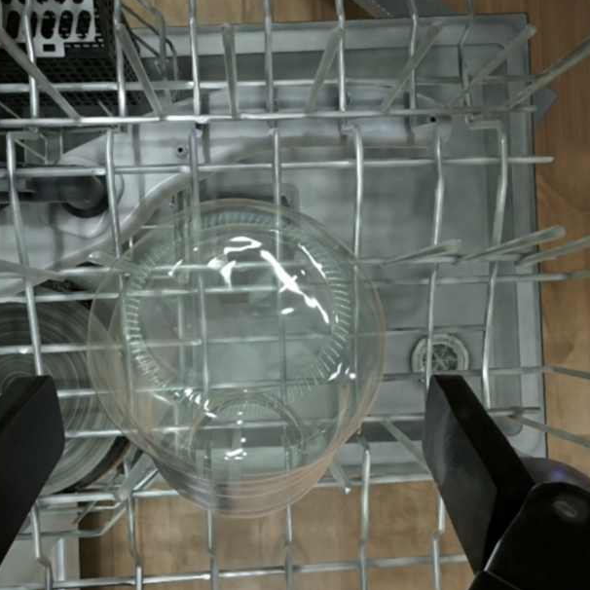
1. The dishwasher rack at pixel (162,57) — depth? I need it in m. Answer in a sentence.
The dishwasher rack at pixel (162,57) appears at a camera distance of 0.446 meters.
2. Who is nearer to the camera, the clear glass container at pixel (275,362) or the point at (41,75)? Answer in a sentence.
In the depth comparison of the clear glass container at pixel (275,362) and the point at (41,75), the closer one is the clear glass container at pixel (275,362).
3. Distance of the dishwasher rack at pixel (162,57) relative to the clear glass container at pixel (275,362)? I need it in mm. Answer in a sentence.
Measured point to point, the clear glass container at pixel (275,362) and the dishwasher rack at pixel (162,57) are 420 millimeters apart.
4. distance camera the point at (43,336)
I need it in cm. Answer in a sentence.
The point at (43,336) is at a depth of 43.3 centimeters.
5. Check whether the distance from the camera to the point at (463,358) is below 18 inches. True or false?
false
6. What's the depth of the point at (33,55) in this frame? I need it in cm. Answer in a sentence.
Seen from the camera, the point at (33,55) lies at a depth of 26.2 centimeters.
